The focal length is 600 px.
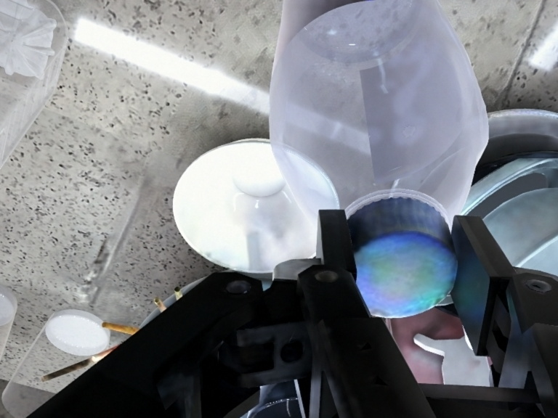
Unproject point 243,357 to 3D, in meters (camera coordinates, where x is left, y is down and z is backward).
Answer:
(0.007, 0.031, -0.122)

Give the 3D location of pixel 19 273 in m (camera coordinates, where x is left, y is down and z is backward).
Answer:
(0.262, 0.065, -0.603)

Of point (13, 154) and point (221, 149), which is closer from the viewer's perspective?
point (221, 149)

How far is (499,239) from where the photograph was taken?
397 millimetres

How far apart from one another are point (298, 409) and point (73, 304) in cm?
26.2

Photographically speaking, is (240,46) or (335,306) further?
(240,46)

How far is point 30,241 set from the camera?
57.5 centimetres

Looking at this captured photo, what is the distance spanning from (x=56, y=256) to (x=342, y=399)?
550mm

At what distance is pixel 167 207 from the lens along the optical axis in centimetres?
54.1

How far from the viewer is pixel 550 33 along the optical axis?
0.424 meters

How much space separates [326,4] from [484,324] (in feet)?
0.468

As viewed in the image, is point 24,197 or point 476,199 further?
point 24,197

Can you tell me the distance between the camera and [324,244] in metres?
0.145

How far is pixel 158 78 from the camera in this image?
0.460 meters

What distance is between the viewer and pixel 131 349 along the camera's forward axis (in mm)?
100

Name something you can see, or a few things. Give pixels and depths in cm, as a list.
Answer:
- thin brown strip [87, 363]: 43.7 cm

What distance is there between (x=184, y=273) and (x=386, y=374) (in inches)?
20.37

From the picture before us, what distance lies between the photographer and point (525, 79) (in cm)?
44.7
